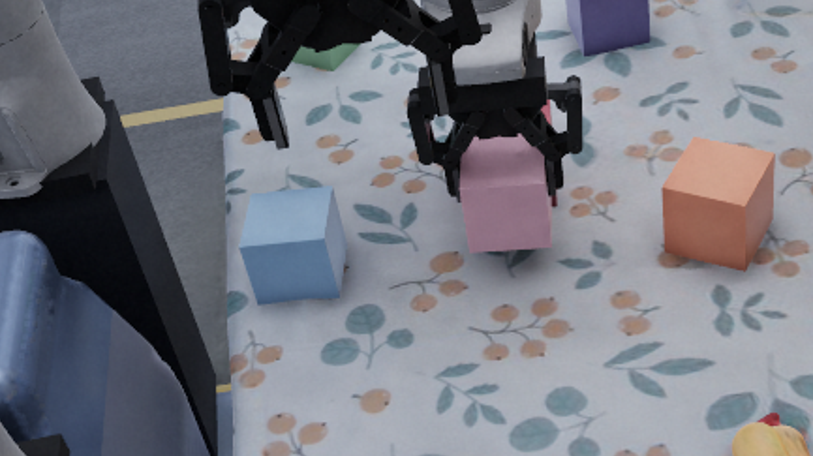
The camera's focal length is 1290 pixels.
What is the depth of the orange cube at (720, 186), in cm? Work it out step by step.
Real span ≈ 9.8 cm
Edges: (705, 262), (729, 144)
Span in the image = √((729 − 705)² + (262 − 144)²) = 120 px
Depth = focal length × real span ÷ span in the image = 1290 × 9.8 ÷ 120 = 105.4 cm
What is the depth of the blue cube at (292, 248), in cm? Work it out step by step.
Real span ≈ 9.3 cm
Edges: (287, 189), (298, 299)
Span in the image = √((298 − 287)² + (299 − 189)²) = 111 px
Depth = focal length × real span ÷ span in the image = 1290 × 9.3 ÷ 111 = 108.1 cm
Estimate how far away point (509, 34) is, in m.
0.90
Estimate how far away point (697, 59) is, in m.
1.28
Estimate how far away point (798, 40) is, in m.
1.28
